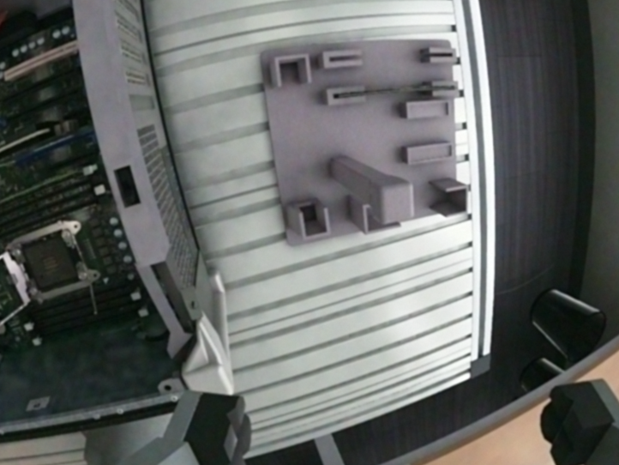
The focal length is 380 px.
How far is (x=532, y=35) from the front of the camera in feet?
3.953

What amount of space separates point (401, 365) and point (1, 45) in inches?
25.12

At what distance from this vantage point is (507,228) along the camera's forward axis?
4.865ft

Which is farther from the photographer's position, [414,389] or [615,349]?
[615,349]

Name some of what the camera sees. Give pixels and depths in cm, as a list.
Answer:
- parts holder tray (315, 132): 38.3 cm

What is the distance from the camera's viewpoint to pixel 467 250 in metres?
0.484

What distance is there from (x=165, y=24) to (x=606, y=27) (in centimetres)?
165.0

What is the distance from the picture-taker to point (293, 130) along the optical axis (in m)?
0.378

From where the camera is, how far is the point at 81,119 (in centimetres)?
31.3

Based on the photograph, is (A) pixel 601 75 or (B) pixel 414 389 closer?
(B) pixel 414 389

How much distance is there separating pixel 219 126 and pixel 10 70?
227mm

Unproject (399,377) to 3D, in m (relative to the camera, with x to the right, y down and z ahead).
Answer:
(0.132, 0.219, 0.534)

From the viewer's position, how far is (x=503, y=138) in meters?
1.334

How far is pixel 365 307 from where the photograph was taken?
1.574 feet

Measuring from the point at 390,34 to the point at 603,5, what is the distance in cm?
145.0

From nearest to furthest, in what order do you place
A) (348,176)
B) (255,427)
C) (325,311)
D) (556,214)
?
(348,176)
(325,311)
(255,427)
(556,214)

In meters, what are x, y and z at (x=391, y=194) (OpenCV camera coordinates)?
(0.059, -0.028, 0.273)

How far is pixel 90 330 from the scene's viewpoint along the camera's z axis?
381 millimetres
